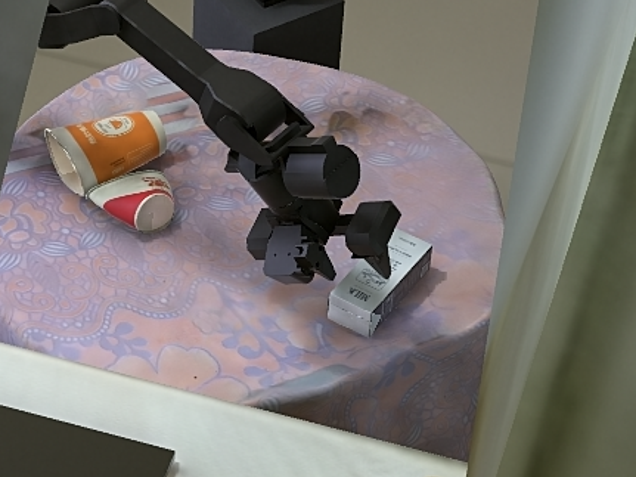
| distance from camera to the orange paper cup @ column 84, row 169 | 3.1 meters. |
| measured depth of the spot at pixel column 384, row 278 | 2.9 meters. |
| lens-to-spot at pixel column 167, row 270 distance | 3.0 meters. |
| 3D distance between the spot at pixel column 334, row 169 and the spot at pixel column 167, row 270 | 0.3 meters. |
